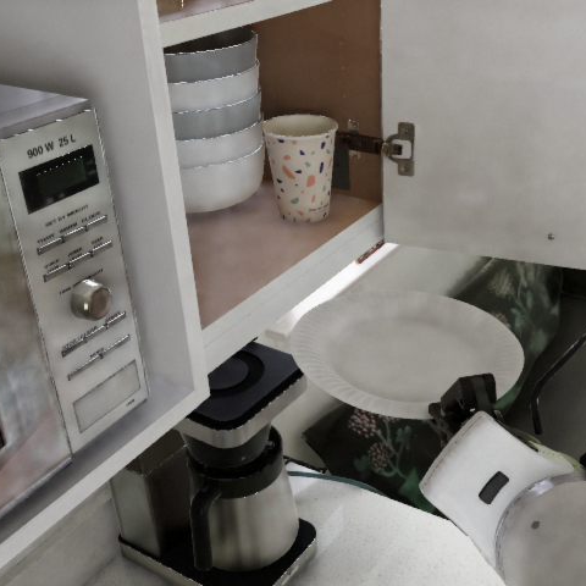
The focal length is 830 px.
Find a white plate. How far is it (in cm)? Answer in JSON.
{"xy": [443, 341], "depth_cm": 83.8}
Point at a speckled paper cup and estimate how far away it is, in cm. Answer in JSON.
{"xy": [314, 147], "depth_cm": 93.8}
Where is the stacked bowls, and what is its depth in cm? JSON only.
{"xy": [215, 182], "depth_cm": 97.5}
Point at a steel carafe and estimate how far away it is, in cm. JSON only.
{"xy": [226, 529], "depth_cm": 113.0}
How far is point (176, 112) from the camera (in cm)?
92.2
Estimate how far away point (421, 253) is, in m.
2.08
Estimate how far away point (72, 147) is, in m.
0.58
